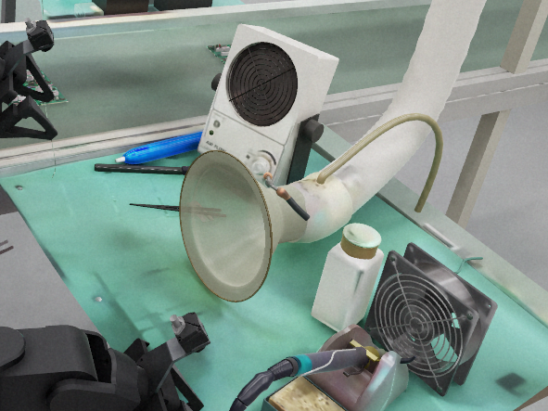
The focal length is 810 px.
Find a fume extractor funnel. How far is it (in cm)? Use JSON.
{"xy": [236, 209], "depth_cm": 104.4}
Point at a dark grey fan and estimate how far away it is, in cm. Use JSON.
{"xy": [414, 289], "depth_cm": 93.8}
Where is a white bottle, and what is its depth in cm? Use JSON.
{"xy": [335, 301], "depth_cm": 96.5}
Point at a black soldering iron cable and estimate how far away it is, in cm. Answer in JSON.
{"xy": [253, 388], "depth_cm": 69.9}
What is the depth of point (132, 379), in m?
0.736
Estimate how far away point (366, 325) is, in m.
0.986
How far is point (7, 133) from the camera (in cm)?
100.1
